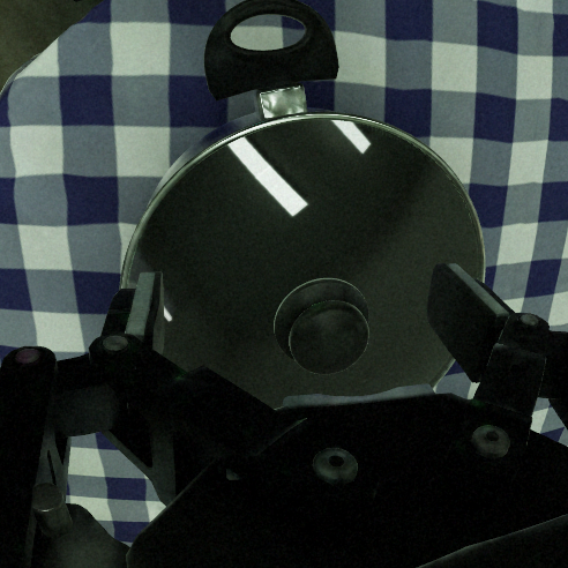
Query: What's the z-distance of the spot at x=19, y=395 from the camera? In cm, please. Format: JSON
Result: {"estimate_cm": 8.8}
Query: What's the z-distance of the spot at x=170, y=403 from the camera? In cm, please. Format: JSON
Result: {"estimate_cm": 8.7}
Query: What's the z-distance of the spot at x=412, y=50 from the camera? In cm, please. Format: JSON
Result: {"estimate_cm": 38.1}
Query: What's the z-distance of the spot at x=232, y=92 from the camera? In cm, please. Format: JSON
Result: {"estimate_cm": 27.8}
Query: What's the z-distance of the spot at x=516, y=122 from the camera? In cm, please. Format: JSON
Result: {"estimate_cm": 42.3}
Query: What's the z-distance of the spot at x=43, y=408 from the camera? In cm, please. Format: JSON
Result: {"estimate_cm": 8.7}
